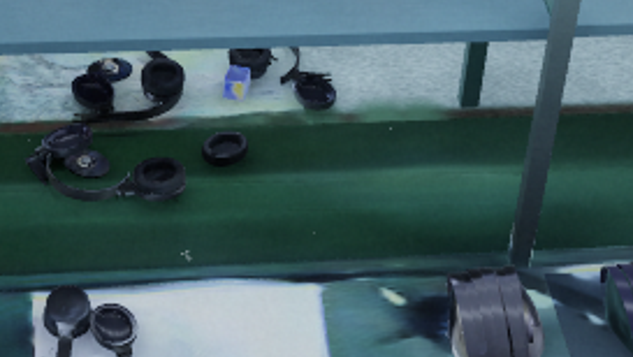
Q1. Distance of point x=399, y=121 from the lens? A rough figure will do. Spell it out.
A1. Four hundred forty-three centimetres

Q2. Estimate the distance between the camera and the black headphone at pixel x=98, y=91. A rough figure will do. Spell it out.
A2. Four hundred forty-two centimetres

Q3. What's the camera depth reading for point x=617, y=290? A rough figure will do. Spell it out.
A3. Three hundred ninety-six centimetres

